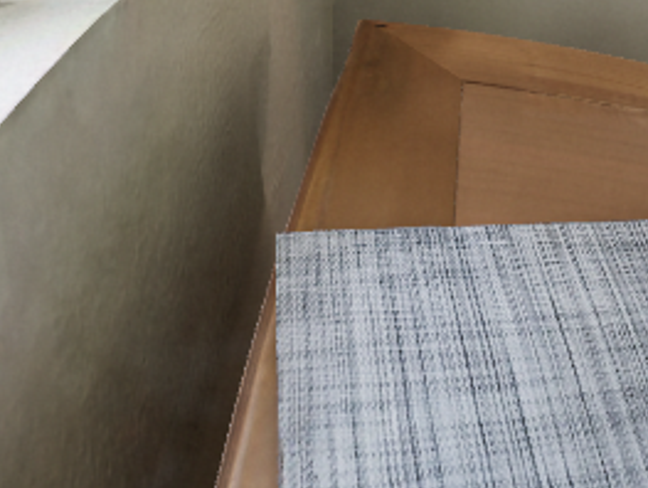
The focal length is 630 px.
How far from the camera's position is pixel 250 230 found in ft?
1.739

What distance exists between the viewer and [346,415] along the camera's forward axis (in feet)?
0.778

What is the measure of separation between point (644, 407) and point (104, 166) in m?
0.259

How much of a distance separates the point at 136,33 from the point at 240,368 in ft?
1.089

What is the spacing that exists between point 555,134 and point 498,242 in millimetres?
111

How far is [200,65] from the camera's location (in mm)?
368

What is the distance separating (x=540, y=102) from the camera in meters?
0.393

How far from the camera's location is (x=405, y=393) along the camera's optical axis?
0.800 feet

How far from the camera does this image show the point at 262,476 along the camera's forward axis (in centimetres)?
22.4

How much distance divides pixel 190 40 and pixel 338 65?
0.476 meters

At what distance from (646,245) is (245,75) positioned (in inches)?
11.92

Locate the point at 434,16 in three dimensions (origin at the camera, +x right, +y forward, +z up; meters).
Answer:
(0.125, 0.719, 0.276)

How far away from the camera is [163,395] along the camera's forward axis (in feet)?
1.213

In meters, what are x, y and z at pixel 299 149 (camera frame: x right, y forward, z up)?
(-0.028, 0.680, 0.102)

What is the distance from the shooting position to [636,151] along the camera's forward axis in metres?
0.358

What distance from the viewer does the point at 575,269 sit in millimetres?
288

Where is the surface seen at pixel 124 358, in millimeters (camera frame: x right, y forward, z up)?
(-105, 313, -57)
